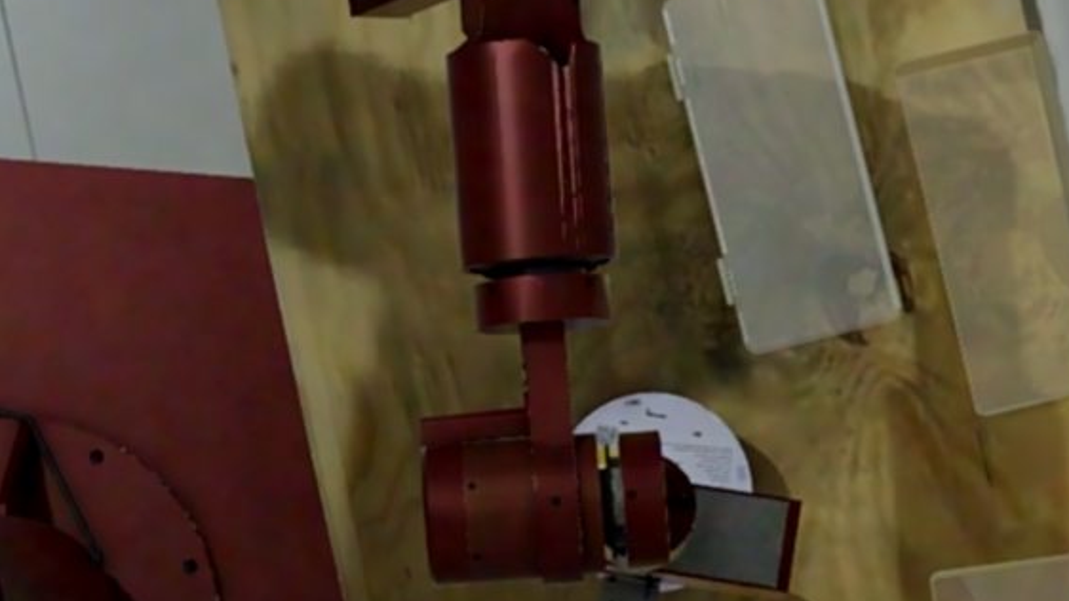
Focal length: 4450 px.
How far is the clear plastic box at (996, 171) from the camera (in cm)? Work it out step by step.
True size ~ 18.1 cm
Endpoints: (966, 46), (1052, 399)
Apparent size = sqrt((1052 - 966)**2 + (399 - 46)**2) = 363 px
Distance from the camera = focal length * true size / apparent size = 4450 * 18.1 / 363 = 221.9 cm
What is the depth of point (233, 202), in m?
2.70
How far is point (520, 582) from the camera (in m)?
2.21
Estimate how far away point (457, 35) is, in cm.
223.3
